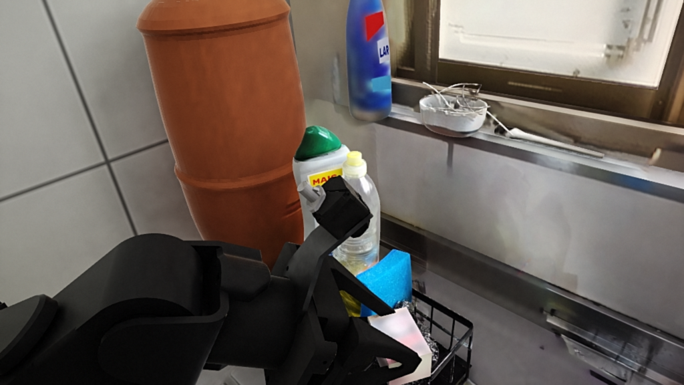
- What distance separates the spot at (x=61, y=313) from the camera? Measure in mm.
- 233 mm
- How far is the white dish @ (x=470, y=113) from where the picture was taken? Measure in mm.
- 546 mm
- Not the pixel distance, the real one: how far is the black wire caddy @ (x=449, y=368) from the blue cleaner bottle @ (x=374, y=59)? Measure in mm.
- 421 mm
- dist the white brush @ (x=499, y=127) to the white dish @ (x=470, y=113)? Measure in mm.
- 51 mm
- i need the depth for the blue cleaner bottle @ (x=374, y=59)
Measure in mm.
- 603 mm
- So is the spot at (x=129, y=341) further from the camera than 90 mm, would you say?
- yes
